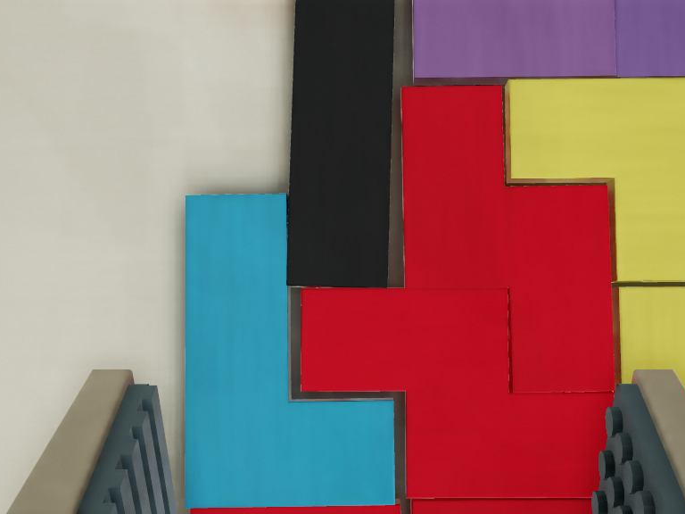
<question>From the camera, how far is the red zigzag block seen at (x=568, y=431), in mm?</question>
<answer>Roughly 122 mm.</answer>
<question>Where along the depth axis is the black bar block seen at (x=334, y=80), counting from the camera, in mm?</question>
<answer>Close to 128 mm.</answer>
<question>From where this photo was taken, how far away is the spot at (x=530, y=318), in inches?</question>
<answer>Depth: 5 in.</answer>
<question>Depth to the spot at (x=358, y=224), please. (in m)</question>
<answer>Somewhere near 0.13 m.</answer>
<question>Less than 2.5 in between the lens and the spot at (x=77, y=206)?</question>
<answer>No</answer>
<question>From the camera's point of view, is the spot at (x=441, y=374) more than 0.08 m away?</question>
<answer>Yes</answer>
